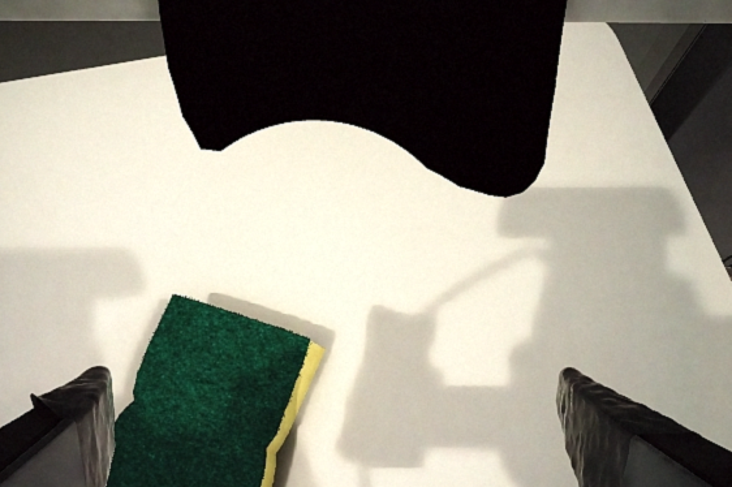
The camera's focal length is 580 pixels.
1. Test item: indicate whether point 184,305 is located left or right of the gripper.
left
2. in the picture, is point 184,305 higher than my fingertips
yes
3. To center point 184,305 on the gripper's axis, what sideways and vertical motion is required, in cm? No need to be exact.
left 6 cm; down 4 cm
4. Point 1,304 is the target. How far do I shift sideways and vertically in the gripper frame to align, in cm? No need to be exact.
left 17 cm; down 6 cm
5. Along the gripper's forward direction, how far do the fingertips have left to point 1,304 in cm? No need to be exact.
around 18 cm
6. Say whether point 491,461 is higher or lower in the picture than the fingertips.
lower
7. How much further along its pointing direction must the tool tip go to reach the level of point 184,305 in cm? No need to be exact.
around 14 cm
